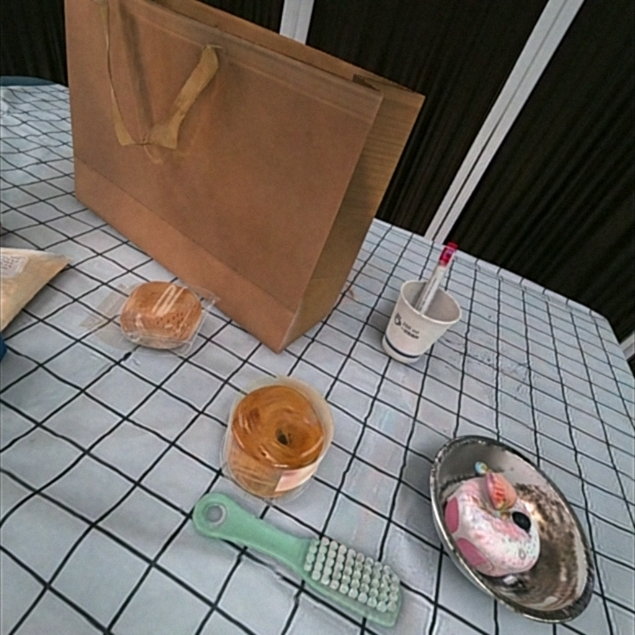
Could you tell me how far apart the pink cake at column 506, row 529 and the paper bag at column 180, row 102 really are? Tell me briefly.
roughly 43.9 centimeters
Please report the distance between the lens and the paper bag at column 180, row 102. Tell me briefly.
The camera is 30.1 centimeters from the paper bag at column 180, row 102.
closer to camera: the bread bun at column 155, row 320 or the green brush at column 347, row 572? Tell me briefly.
The green brush is in front.
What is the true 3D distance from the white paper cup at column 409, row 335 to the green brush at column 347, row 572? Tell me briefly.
Best guess: 24.3 centimeters.
